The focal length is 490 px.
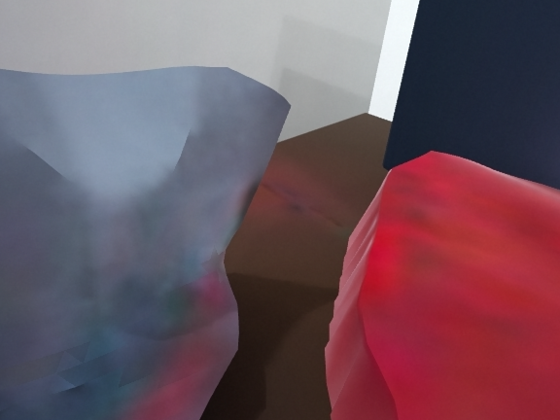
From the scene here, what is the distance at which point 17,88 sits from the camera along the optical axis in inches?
5.70

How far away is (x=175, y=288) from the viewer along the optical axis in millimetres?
194

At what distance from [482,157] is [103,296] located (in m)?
0.219

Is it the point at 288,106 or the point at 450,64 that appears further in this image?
the point at 450,64

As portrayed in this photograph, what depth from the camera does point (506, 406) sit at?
0.110m

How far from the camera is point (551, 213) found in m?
0.189

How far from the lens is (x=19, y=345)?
15.2 cm

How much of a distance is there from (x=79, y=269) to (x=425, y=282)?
4.18 inches

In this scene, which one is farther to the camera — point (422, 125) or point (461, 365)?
point (422, 125)

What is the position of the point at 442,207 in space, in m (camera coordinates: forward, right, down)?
(0.192, 0.065, -0.001)

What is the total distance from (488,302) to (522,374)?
1.04 inches

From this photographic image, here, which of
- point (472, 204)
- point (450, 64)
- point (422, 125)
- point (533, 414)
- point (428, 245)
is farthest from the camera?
point (422, 125)

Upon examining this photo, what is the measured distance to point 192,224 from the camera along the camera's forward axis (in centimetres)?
19.5

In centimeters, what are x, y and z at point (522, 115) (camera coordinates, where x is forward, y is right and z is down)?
(25.2, 12.7, -5.0)

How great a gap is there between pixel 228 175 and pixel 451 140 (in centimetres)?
16.3

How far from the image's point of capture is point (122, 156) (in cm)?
15.6

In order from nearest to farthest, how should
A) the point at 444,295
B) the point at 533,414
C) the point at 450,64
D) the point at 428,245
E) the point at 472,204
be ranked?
the point at 533,414
the point at 444,295
the point at 428,245
the point at 472,204
the point at 450,64

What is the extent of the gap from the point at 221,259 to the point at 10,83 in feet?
0.389

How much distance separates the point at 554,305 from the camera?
0.138 meters

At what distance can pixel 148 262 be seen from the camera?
17.2cm

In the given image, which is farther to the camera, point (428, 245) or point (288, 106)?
point (288, 106)

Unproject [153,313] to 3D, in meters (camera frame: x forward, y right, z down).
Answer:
(0.181, -0.047, 0.038)

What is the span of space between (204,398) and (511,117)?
0.682ft
